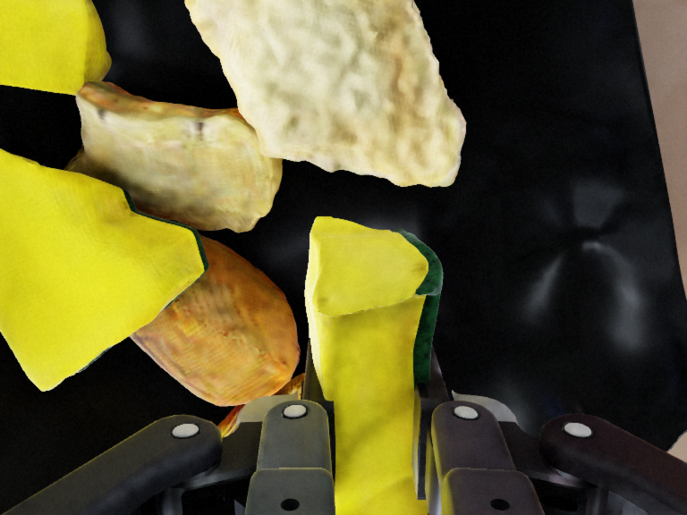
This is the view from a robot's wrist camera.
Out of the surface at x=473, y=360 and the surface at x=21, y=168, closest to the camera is the surface at x=21, y=168.
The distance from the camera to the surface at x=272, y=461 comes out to 9.5 cm.
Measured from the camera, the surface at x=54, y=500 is 8.6 cm away.
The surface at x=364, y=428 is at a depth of 12.2 cm.
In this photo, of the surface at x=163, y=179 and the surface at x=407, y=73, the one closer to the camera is the surface at x=407, y=73.
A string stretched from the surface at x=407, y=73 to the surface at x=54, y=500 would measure 12.6 cm.
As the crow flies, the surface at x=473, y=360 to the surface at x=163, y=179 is 12.7 cm.
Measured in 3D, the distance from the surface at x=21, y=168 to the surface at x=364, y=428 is 12.5 cm.
